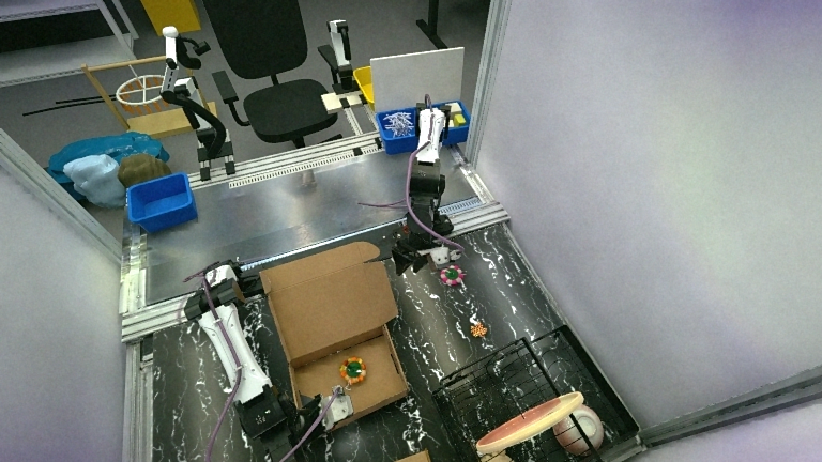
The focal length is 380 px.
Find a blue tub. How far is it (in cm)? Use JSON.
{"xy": [143, 199], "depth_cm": 132.9}
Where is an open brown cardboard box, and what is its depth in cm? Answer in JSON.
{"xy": [330, 309], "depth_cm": 100.4}
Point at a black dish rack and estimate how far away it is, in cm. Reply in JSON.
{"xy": [588, 363], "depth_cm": 98.8}
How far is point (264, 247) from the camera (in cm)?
125.4
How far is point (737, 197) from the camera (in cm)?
62.1
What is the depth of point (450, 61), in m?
1.476
